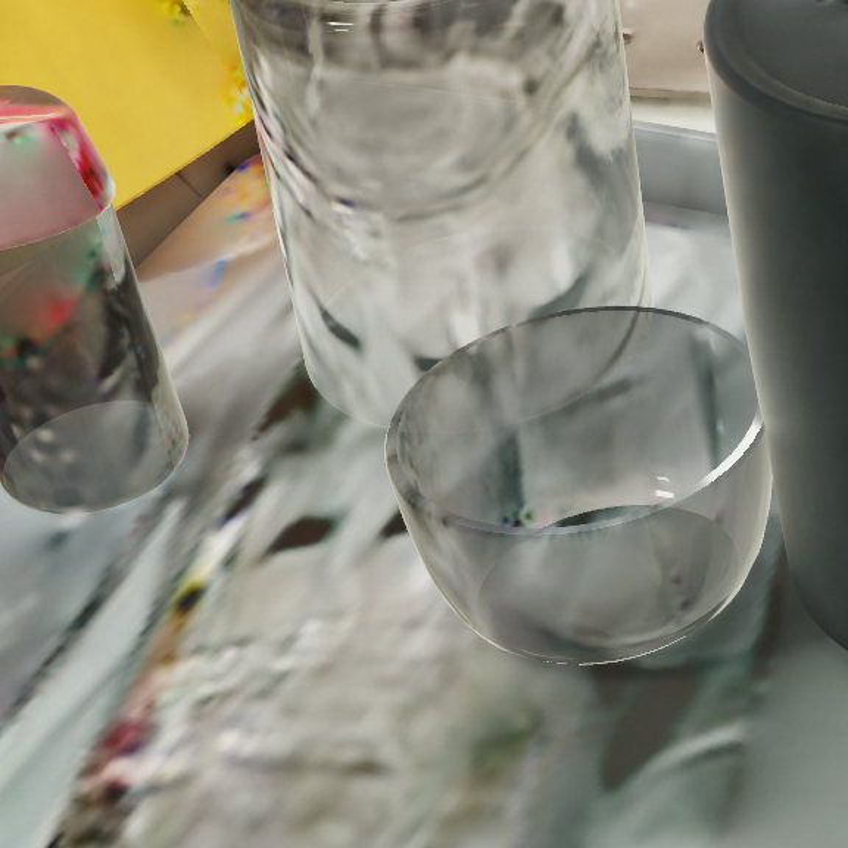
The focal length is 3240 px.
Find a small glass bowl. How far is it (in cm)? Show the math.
Location: (652, 398)
Edges: (406, 525), (768, 448)
Apparent size = sqrt((768 - 406)^2 + (525 - 448)^2) = 370 px
Real size: about 6.1 cm
Distance = focal length * real size / apparent size = 3240 * 6.1 / 370 = 53.4 cm
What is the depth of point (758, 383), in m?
0.53
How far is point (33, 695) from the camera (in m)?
0.56
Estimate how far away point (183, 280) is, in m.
0.67
